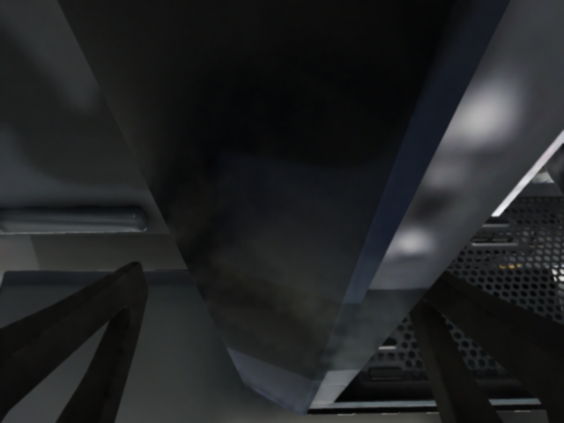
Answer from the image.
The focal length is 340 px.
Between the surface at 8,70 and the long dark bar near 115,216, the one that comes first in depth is the surface at 8,70.
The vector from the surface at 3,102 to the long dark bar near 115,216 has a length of 13.4 centimeters.
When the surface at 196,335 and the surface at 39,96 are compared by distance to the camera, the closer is the surface at 39,96.
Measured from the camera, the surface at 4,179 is 32.9 centimeters away.
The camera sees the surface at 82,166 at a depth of 31.7 centimeters.
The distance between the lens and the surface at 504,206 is 25.1 centimeters.
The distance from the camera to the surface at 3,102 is 26.0 centimeters.
